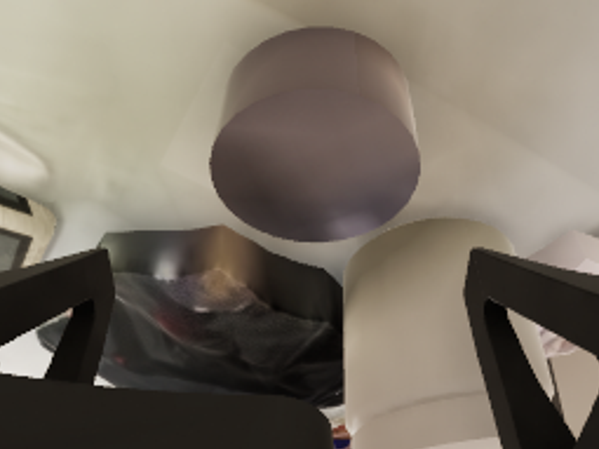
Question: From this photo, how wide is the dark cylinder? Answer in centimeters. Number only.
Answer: 4.8

